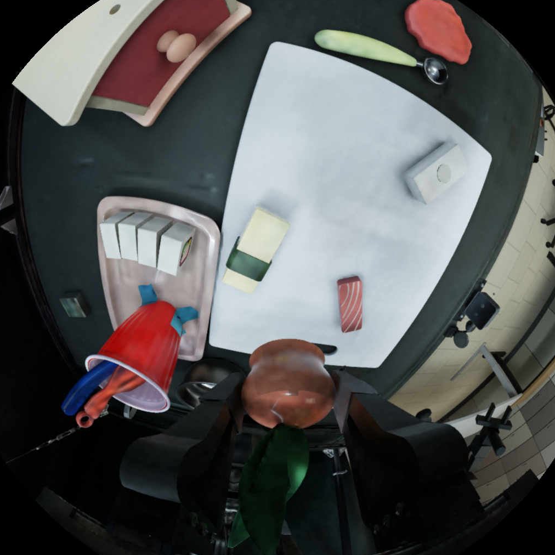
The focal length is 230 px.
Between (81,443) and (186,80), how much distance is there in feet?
2.640

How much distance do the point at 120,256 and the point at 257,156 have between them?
0.161 meters

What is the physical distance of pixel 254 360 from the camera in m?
0.109

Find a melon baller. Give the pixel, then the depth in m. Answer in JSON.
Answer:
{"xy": [350, 47], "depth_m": 0.114}

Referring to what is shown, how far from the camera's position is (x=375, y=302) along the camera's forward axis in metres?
0.262

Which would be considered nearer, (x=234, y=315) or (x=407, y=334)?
(x=234, y=315)

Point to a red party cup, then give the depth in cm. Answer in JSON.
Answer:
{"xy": [153, 358], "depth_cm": 18.6}

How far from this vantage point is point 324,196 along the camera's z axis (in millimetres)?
197

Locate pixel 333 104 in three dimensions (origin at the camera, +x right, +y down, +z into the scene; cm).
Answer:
(4.8, -14.9, 15.2)

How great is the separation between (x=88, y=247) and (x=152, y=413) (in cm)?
47.8

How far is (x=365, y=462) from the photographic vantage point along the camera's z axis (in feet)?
0.215

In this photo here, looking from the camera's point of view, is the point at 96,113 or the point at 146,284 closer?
the point at 96,113

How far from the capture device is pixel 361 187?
19.1 cm

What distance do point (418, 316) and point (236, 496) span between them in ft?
1.674

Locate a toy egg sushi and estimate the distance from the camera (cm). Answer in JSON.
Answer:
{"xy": [260, 251], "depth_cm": 18.9}

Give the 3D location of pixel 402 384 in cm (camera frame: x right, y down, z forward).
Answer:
(26.1, 22.3, 39.1)

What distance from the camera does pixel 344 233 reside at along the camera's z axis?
21.6cm

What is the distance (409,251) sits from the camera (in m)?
0.226

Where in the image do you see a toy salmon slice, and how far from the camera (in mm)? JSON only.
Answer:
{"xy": [354, 320], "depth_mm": 260}

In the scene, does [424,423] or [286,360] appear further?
[286,360]

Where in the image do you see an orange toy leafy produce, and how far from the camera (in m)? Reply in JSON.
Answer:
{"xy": [291, 394], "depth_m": 0.081}

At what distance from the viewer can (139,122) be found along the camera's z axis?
149mm
